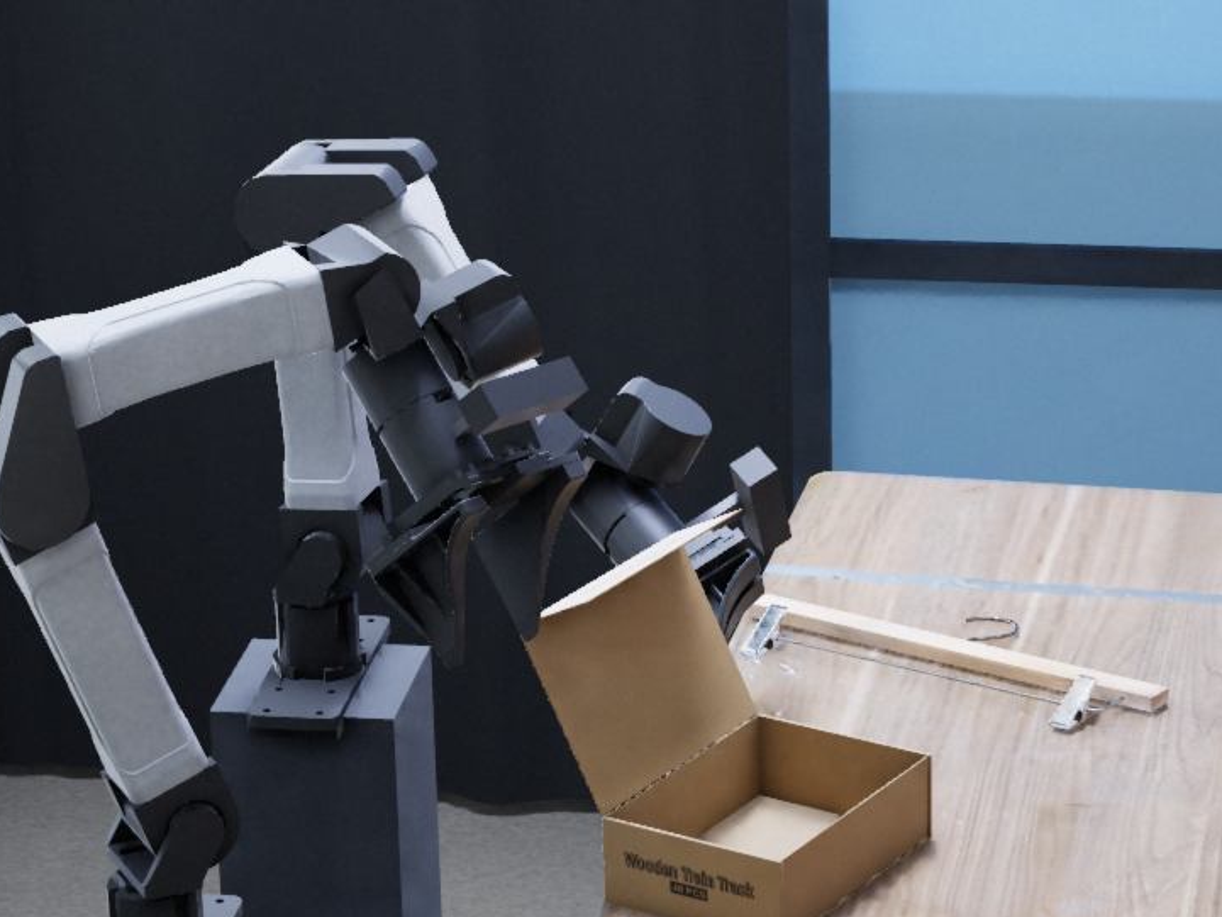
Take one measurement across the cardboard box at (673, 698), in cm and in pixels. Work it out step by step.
Physical size ≈ 27.6 cm
Edges: (588, 583), (830, 911)
Size in the image = √((830 − 588)² + (911 − 583)²) = 408 px
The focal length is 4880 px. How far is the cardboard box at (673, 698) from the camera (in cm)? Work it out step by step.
Depth = focal length × physical size ÷ size in the image = 4880 × 27.6 ÷ 408 = 330.1 cm
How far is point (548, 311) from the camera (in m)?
5.251
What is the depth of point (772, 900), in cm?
323.7
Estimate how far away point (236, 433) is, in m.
5.373
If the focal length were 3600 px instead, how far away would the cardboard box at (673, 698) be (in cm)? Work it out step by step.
Depth = focal length × physical size ÷ size in the image = 3600 × 27.6 ÷ 408 = 243.5 cm
